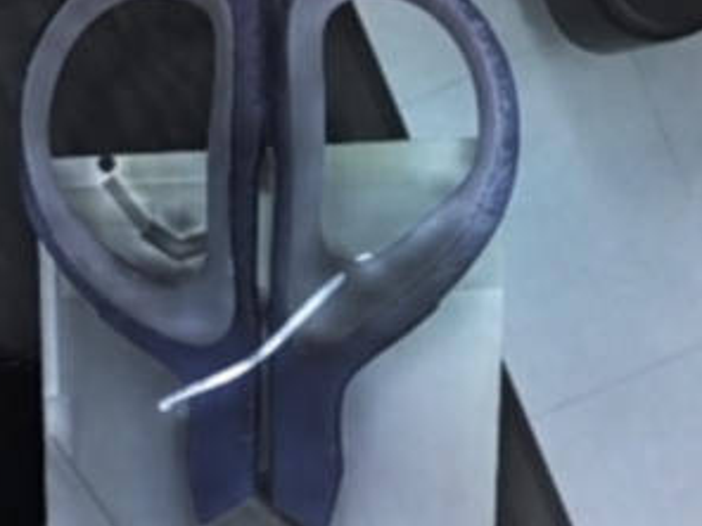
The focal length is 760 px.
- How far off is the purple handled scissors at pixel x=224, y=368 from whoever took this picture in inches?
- 4.4 inches
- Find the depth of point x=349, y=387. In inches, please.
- 4.9 inches
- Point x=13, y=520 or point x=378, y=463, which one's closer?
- point x=378, y=463
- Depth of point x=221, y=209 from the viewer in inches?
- 4.2 inches
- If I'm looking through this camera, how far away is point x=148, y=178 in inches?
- 4.5 inches
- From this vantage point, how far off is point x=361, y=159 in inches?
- 4.6 inches
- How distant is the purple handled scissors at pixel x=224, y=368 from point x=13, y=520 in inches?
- 2.9 inches
